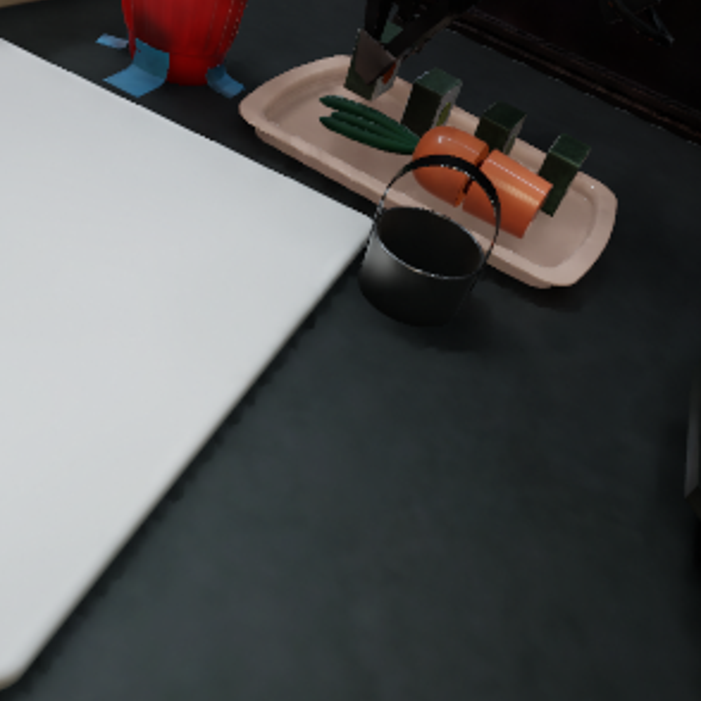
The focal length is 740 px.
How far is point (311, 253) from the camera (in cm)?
35.2
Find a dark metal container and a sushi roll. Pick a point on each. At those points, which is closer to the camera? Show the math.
Dark metal container: at (408, 230), depth: about 37.5 cm
Sushi roll: at (363, 91), depth: about 47.3 cm
Compare the depths: 37.5 < 47.3
Closer to the camera: dark metal container
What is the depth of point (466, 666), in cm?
23.8
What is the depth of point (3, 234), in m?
0.298
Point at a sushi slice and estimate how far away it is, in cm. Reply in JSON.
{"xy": [573, 151], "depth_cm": 45.2}
